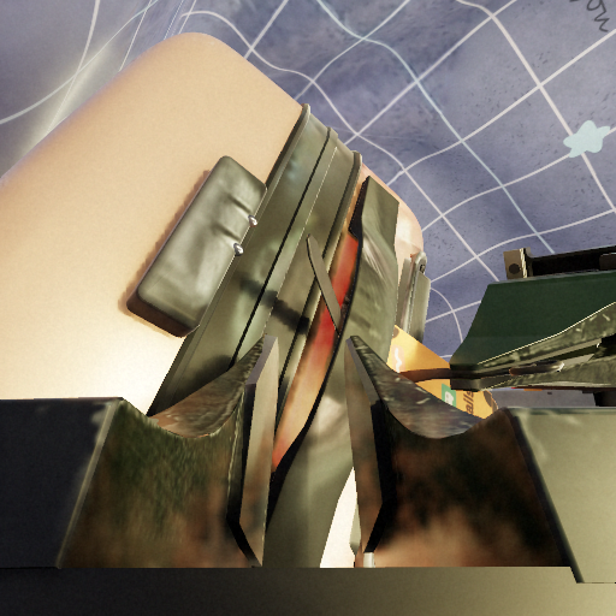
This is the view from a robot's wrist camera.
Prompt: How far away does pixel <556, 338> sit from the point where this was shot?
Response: 17.2 cm.

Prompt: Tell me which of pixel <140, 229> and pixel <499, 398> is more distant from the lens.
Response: Pixel <499, 398>.

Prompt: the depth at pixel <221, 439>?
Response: 7.2 cm.

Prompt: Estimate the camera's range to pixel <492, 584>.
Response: 2.6 cm.

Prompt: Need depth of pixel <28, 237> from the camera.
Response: 13.8 cm.

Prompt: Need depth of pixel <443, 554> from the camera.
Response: 5.3 cm.

